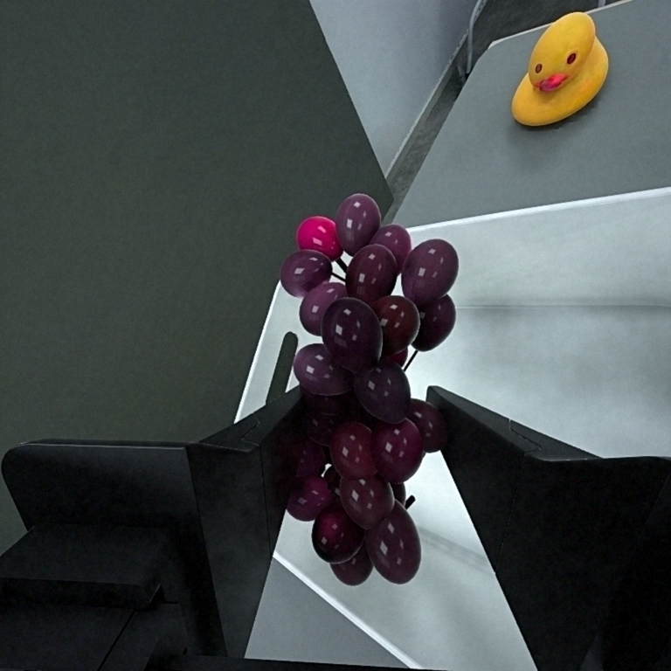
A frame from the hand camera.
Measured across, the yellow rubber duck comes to 2.5 inches.
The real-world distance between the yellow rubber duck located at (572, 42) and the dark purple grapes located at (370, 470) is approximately 12.6 inches.
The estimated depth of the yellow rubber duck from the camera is 7.2 inches.
